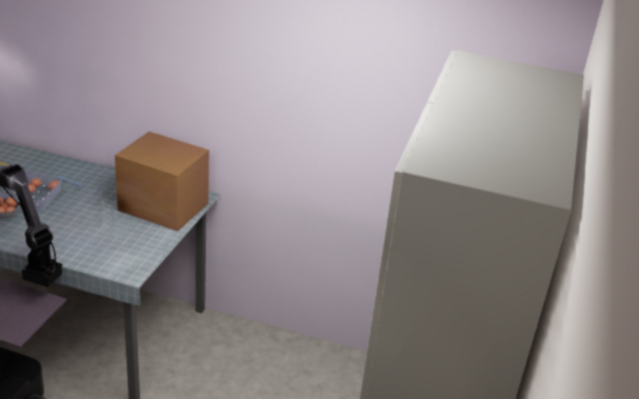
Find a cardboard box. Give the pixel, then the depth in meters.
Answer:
(158,179), 3.713 meters

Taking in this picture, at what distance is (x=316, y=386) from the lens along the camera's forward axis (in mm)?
4106

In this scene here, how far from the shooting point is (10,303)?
352.8cm

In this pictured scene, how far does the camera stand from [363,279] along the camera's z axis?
411.8cm

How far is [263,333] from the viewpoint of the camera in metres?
4.394

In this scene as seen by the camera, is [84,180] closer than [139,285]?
No

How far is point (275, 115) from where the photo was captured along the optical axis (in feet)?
12.452

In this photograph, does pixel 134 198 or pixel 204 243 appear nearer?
pixel 134 198

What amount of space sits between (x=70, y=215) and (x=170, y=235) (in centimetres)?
48.4

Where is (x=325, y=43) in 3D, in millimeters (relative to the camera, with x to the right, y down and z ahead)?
(27, -662, 3544)

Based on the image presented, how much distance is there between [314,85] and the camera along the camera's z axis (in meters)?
3.661

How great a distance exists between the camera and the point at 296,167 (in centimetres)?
390.3

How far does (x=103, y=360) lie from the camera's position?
4.133 metres

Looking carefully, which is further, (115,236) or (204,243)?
(204,243)

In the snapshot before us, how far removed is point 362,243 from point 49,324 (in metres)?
1.687

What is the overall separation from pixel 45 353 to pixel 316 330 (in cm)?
136.1

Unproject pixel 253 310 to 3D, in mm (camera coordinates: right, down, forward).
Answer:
(-352, 591, 4440)

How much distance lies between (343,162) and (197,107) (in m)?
0.734
